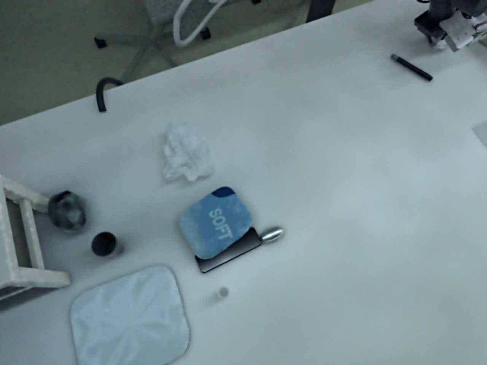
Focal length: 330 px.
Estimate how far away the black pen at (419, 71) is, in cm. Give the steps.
Actual span ≈ 10.4 cm
Opposite edges: (397, 58), (431, 79)
Span in the image = √((431 - 397)² + (79 - 58)²) = 40 px
Distance = focal length × actual span / span in the image = 330 × 10.4 / 40 = 85.8 cm
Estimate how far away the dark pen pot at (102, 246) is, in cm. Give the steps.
Actual span ≈ 4.9 cm
Opposite edges: (107, 231), (107, 256)
Span in the image = 256 - 231 = 25 px
Distance = focal length × actual span / span in the image = 330 × 4.9 / 25 = 64.7 cm
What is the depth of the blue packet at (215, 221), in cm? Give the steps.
Actual span ≈ 14.2 cm
Opposite edges: (187, 241), (243, 203)
Span in the image = √((243 - 187)² + (241 - 203)²) = 68 px
Distance = focal length × actual span / span in the image = 330 × 14.2 / 68 = 68.9 cm
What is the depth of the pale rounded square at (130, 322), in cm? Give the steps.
Actual span ≈ 22.2 cm
Opposite edges: (73, 337), (182, 309)
Span in the image = √((182 - 73)² + (337 - 309)²) = 113 px
Distance = focal length × actual span / span in the image = 330 × 22.2 / 113 = 64.8 cm
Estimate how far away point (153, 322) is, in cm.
66.6
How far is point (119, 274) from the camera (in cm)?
70.3
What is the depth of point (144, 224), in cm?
73.9
